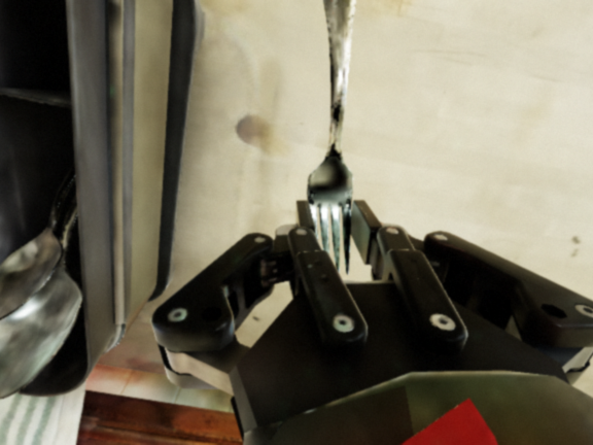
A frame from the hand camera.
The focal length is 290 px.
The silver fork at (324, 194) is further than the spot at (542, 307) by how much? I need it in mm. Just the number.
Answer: 80
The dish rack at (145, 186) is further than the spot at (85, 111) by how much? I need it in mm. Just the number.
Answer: 74
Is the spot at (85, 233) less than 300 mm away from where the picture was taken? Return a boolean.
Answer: True
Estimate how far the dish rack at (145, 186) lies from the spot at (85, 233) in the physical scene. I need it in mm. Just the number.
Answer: 65
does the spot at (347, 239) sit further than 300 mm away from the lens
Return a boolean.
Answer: False
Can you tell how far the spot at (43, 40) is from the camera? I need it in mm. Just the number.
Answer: 156
